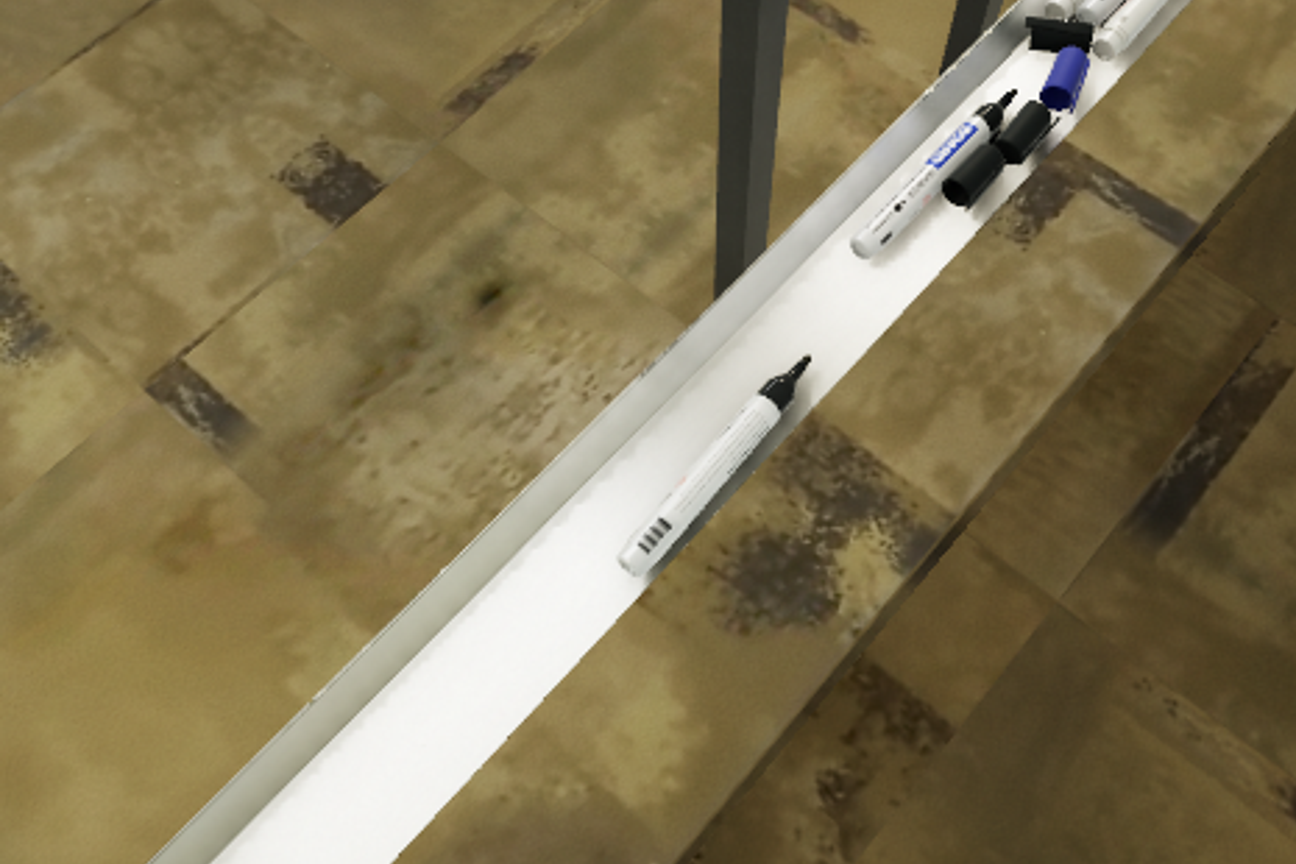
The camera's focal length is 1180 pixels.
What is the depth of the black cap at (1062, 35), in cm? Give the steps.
Actual span ≈ 3.0 cm
Endpoints: (1031, 34), (1092, 37)
Apparent span = √((1092 − 1031)² + (37 − 34)²) = 61 px
Depth = focal length × actual span ÷ apparent span = 1180 × 3.0 ÷ 61 = 58.0 cm
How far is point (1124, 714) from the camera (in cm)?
130.1
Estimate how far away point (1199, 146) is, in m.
1.620
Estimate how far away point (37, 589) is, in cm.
135.5
